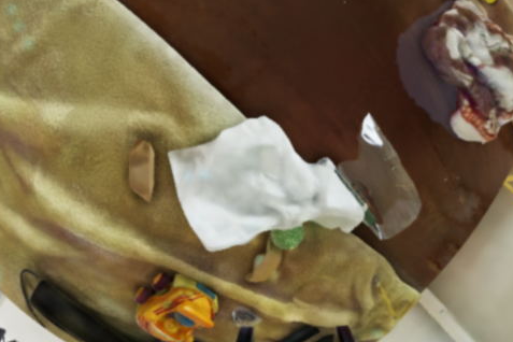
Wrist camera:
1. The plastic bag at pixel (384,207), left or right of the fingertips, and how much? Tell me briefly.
Approximately 115 millimetres to the right.
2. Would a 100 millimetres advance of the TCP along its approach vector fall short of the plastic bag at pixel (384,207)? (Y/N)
Y.
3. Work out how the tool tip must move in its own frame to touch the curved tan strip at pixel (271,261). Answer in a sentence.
Measured from the fingertips in the gripper frame, the curved tan strip at pixel (271,261) lies 20 millimetres to the left, 22 millimetres down and 160 millimetres forward.
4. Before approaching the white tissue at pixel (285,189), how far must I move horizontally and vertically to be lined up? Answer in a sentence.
That's 4 millimetres to the left and 69 millimetres up.
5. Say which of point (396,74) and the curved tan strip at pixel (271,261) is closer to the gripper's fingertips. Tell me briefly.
Looks like the curved tan strip at pixel (271,261).
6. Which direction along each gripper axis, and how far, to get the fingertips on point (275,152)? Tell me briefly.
13 millimetres to the left, 104 millimetres up and 109 millimetres forward.
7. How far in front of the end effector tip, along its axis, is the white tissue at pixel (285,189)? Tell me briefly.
Looks like 117 millimetres.
